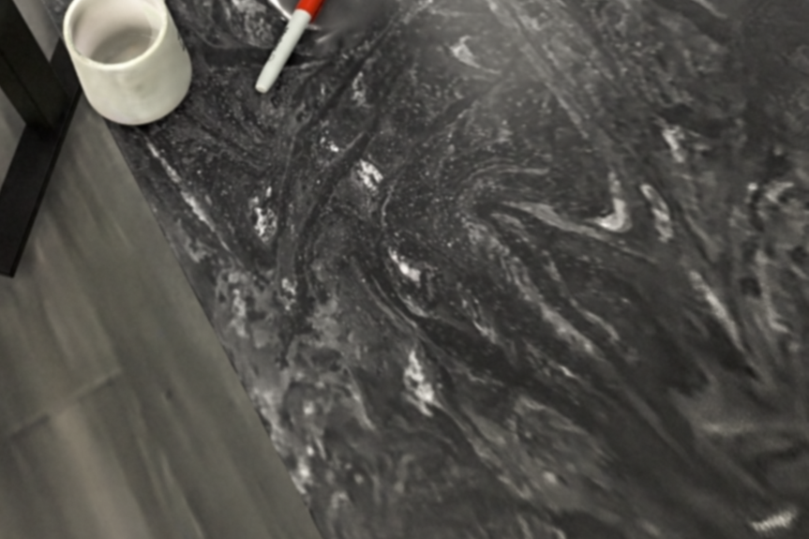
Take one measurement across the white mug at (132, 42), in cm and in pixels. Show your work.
Physical size ≈ 9.3 cm
Opposite edges: (71, 59), (177, 31)
Size in pixels = √((177 − 71)² + (59 − 31)²) = 110 px
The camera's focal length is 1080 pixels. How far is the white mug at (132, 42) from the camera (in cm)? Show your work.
Depth = focal length × physical size / size in pixels = 1080 × 9.3 / 110 = 91.3 cm
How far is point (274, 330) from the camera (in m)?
0.903
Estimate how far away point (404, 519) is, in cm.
83.8
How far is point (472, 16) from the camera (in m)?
1.024
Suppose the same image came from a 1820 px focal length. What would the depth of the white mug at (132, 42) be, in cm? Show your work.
Depth = focal length × physical size / size in pixels = 1820 × 9.3 / 110 = 153.9 cm
